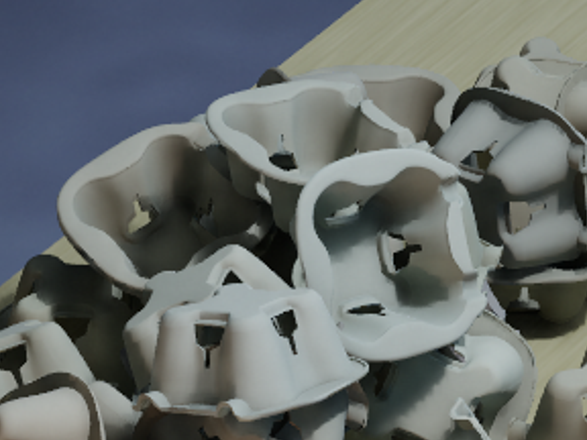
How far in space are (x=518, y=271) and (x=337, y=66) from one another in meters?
0.247

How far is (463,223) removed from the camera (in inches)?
101.10

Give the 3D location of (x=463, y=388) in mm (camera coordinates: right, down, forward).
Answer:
(90, 89, 2520)

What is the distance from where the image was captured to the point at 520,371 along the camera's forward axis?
2.560 m

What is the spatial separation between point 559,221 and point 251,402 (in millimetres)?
341

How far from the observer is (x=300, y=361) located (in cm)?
241.2

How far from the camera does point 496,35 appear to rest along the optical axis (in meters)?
2.989

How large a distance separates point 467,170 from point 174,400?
316 mm

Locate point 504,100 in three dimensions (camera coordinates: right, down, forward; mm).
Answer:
(119, -67, 2676)

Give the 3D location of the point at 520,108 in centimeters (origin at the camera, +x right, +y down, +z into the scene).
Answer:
(12.8, -6.2, 266.9)

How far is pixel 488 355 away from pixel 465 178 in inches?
6.28

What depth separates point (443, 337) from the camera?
2.490 meters

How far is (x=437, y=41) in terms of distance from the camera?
2.982m

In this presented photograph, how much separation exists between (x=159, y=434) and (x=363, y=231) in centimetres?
17.2

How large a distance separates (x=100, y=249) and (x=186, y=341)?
21.8cm

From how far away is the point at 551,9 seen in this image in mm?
3016

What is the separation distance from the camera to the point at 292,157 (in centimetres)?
264.7

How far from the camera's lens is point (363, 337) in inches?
97.60
